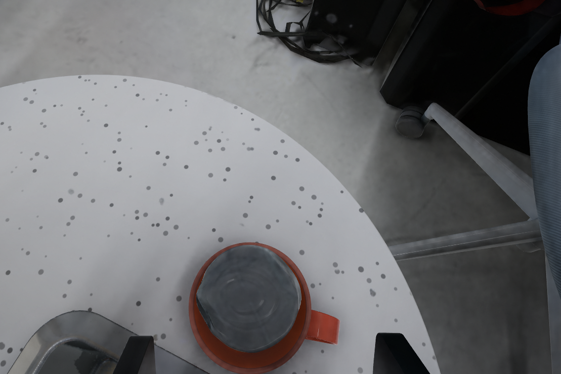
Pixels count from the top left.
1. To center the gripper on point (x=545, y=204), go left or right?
right
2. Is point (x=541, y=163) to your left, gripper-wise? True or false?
false
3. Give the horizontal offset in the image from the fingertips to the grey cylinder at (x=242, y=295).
0.7 cm to the left
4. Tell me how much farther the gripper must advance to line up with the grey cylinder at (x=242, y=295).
about 3.3 cm
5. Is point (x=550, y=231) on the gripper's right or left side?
right
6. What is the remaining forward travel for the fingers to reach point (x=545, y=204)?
about 25.1 cm
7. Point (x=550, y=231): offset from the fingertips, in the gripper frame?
29.1 cm to the right; 5.8 cm down; 23.6 cm forward
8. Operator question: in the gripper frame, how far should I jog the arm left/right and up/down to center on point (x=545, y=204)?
29.5 cm to the right; 3.5 cm down
